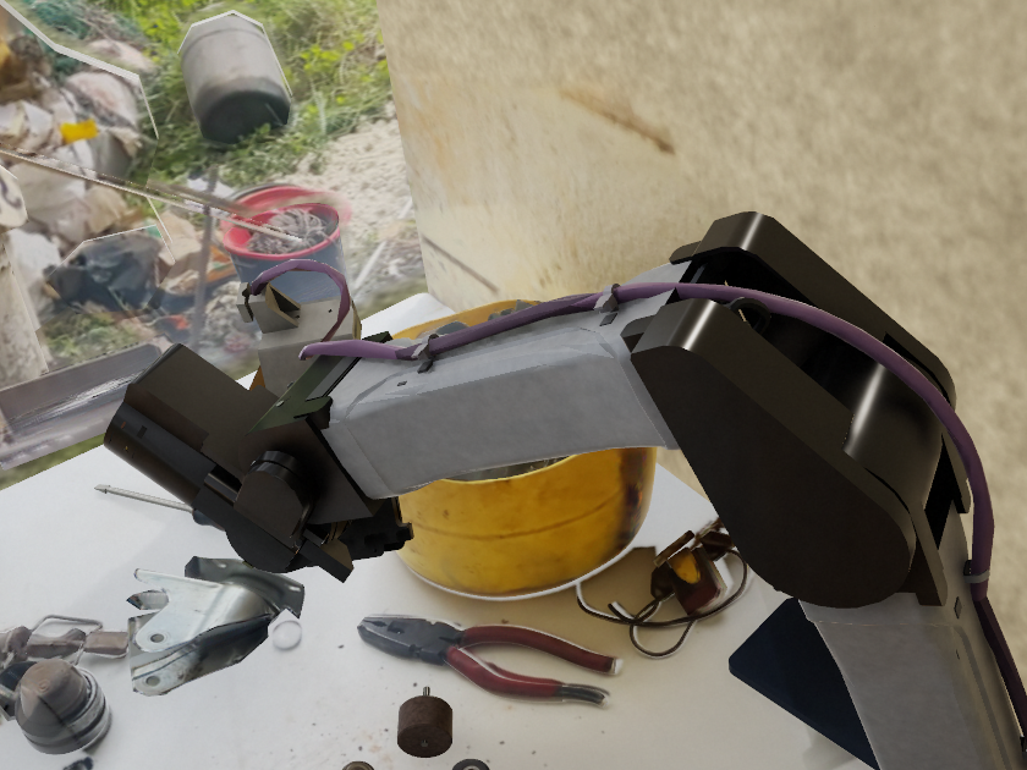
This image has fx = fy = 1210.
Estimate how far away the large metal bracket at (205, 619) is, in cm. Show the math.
Physical size ≈ 12.6 cm
Opposite edges: (128, 636), (304, 599)
Size in pixels = √((304 − 128)² + (636 − 599)²) = 180 px
Distance = focal length × physical size ÷ size in pixels = 1210 × 12.6 ÷ 180 = 84.7 cm
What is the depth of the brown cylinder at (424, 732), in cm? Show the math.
Physical size ≈ 4.8 cm
Opposite edges: (424, 686), (424, 757)
Size in pixels = 757 − 686 = 71 px
Distance = focal length × physical size ÷ size in pixels = 1210 × 4.8 ÷ 71 = 81.8 cm
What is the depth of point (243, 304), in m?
0.69
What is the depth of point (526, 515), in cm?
84.6
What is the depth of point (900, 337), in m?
0.46
